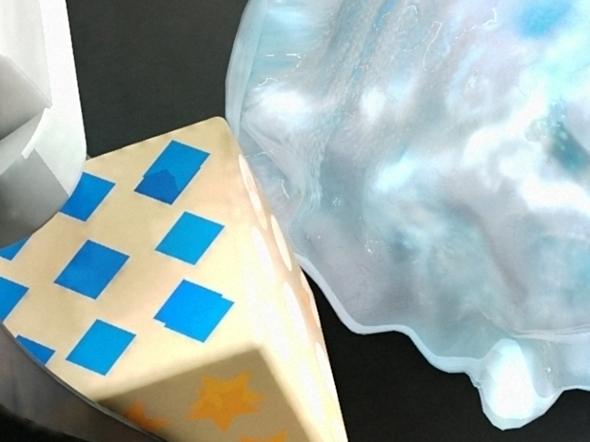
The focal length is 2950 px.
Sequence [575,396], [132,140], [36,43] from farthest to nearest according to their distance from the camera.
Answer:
[132,140] → [575,396] → [36,43]

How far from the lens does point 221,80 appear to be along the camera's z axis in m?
0.789

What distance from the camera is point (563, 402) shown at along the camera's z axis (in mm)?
699

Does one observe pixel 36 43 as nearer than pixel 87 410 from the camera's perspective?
Yes

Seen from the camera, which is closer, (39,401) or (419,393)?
(39,401)

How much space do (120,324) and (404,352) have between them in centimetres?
21.4

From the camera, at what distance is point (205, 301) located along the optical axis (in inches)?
19.79

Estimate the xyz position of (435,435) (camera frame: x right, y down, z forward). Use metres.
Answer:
(0.033, 0.050, 0.691)

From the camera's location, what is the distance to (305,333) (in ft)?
1.760

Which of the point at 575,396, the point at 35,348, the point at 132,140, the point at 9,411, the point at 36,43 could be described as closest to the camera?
the point at 36,43

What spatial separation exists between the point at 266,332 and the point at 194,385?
0.60 inches

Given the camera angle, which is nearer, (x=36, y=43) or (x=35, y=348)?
(x=36, y=43)

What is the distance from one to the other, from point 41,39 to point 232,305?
0.105 m

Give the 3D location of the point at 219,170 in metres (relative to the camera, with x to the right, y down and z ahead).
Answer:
(-0.013, -0.009, 0.522)

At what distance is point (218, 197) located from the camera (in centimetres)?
51.8

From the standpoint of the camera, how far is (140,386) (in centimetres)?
49.8

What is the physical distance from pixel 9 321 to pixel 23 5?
0.396ft

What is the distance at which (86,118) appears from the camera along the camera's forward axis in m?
0.778

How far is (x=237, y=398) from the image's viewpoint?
0.503 metres

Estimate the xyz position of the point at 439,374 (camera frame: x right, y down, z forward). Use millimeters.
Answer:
(35, 37, 706)

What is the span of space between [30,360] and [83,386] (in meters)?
0.019

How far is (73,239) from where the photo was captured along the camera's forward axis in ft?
1.715

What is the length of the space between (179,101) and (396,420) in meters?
0.130
